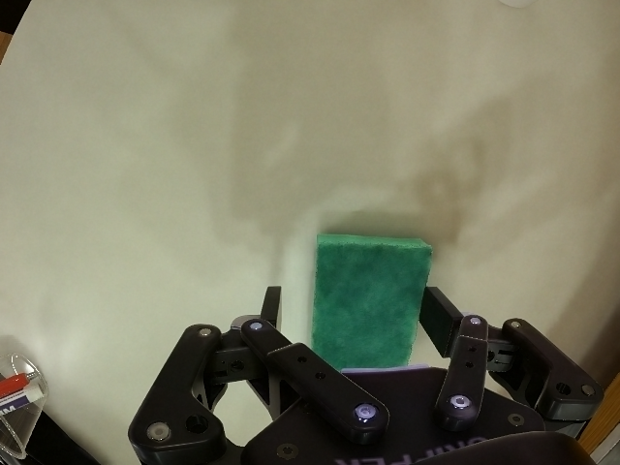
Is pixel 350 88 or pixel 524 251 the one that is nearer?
pixel 350 88

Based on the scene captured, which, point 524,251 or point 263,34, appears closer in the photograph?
point 263,34

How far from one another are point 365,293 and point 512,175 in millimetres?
119

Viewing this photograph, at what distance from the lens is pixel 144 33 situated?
140 millimetres

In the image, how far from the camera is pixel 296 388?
0.257 feet

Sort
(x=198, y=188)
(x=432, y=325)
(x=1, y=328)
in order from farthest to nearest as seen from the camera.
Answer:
(x=1, y=328) > (x=198, y=188) > (x=432, y=325)

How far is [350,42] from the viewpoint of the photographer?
14.6 cm

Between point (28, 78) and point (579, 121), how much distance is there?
15.73 inches

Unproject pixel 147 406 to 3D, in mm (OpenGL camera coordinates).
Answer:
(-42, -45, -65)

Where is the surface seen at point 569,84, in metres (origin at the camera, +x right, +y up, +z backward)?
(0.183, 0.104, -0.149)

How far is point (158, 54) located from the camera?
14.4cm

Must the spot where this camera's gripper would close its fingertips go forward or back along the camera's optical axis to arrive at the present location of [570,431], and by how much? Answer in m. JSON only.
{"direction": "back", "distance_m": 0.107}

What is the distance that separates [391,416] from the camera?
71mm

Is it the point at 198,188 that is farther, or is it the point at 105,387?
the point at 105,387

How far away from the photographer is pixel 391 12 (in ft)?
0.464

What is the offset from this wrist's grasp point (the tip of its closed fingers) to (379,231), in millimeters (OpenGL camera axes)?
(16, 36, -5)

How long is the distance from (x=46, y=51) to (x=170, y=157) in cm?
13.7

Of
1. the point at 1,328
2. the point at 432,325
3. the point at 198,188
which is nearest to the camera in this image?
the point at 432,325

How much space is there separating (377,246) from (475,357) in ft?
0.263

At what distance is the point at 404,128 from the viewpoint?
0.158 m

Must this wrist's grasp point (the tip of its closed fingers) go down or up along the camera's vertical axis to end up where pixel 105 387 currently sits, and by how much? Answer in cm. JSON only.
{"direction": "down", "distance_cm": 9.5}

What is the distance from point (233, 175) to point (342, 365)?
0.125m

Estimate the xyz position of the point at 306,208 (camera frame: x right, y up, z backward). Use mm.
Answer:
(-2, 13, -168)

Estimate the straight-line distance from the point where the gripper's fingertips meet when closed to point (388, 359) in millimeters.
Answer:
48

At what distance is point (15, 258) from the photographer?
172 mm

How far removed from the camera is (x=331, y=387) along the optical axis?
7.4 centimetres

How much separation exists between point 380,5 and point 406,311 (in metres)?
0.174
